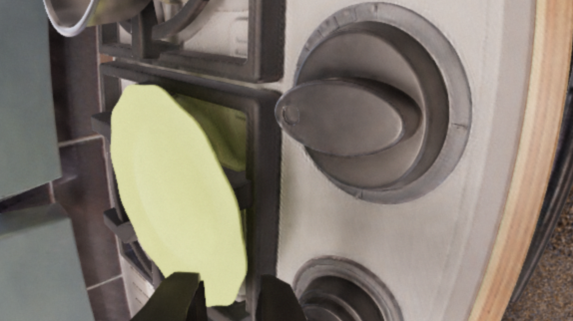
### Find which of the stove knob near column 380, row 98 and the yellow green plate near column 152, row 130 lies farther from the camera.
yellow green plate

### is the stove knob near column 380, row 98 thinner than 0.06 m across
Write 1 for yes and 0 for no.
1

